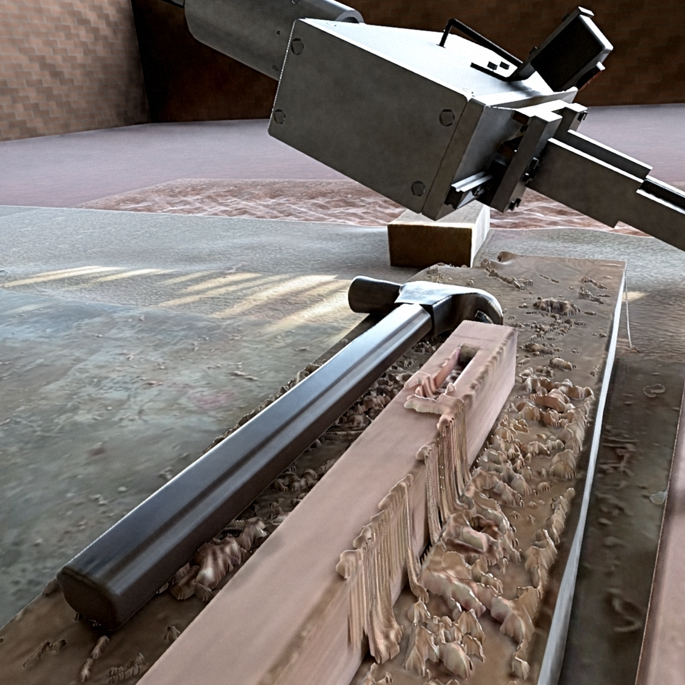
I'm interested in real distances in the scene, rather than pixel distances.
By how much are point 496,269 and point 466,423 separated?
300 millimetres

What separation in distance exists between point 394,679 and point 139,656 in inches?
3.07

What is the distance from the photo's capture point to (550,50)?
0.814ft

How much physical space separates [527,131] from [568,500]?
0.15 metres

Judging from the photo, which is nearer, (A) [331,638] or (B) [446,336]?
(A) [331,638]

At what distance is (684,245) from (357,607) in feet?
0.59

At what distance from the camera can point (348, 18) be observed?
0.29m

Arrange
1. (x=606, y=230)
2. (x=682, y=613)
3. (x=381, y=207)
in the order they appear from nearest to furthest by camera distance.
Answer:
(x=682, y=613) < (x=606, y=230) < (x=381, y=207)

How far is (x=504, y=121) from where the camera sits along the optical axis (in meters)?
0.23

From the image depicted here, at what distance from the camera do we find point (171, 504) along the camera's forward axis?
22.7cm

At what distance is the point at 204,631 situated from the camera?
0.15 m

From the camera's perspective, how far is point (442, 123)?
0.21m

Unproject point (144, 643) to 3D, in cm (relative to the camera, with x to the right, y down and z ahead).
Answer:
(-6.3, 9.6, 19.5)

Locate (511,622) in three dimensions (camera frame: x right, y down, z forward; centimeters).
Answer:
(5.4, 8.9, 19.5)

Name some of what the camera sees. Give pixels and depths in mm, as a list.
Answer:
- light wooden beam (286, 635): 152 mm

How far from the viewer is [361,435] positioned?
0.24 meters

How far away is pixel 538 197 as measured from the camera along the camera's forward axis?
2079 millimetres
